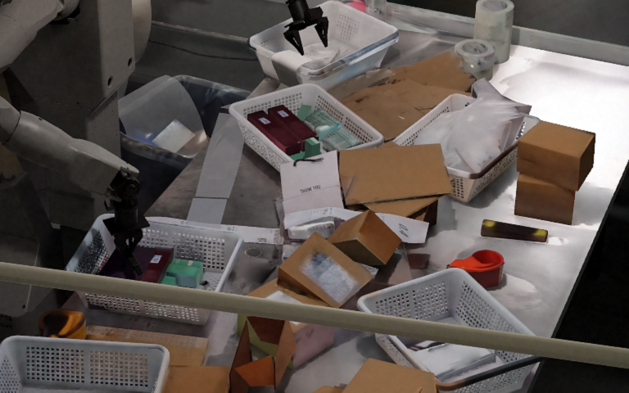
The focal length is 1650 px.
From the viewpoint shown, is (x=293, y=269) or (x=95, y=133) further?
(x=95, y=133)

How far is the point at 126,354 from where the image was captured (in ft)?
13.115

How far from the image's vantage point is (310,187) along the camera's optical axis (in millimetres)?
4455

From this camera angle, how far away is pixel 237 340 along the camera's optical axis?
4.076m

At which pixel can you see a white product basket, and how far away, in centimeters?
[214,273], 430.6 centimeters

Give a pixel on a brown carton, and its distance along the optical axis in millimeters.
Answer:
(324, 263), 4072 millimeters

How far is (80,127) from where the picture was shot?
4.542 metres

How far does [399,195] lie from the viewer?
4.418 meters

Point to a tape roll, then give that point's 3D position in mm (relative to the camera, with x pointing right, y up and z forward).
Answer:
[474, 46], at (511, 480, 5267)

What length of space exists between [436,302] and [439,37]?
5.188ft

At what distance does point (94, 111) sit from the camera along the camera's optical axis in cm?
455.0

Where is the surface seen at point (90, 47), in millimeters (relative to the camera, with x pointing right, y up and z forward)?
(-596, 398, 4389)

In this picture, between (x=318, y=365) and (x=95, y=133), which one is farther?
(x=95, y=133)

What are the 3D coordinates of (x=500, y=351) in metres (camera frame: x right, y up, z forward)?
(0.449, -0.376, 3.997)

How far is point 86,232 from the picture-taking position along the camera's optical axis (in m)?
4.774

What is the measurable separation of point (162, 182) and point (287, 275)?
108.3cm

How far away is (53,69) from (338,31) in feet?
4.071

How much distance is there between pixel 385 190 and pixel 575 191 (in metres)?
0.519

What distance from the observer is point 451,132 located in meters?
4.716

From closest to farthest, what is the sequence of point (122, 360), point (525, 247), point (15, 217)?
1. point (122, 360)
2. point (525, 247)
3. point (15, 217)
